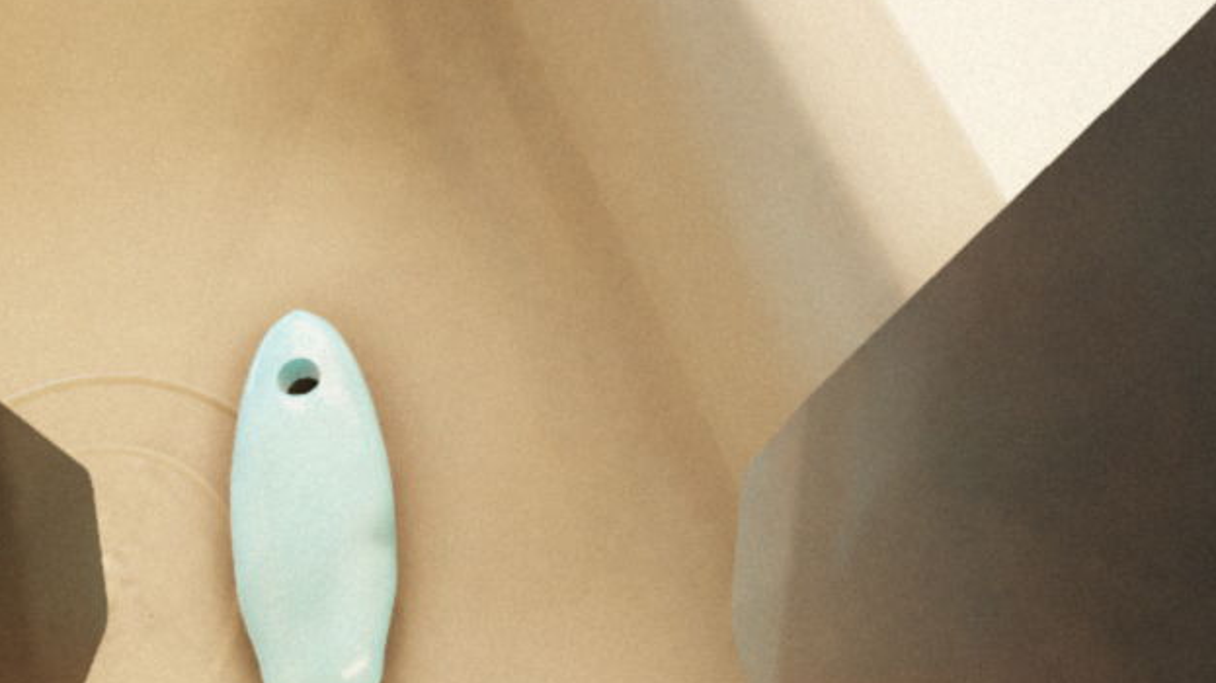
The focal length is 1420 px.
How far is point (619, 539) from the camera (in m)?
0.18
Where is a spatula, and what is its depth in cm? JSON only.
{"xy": [323, 488], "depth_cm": 17.2}
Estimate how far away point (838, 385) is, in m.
0.07
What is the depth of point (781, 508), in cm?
7.8
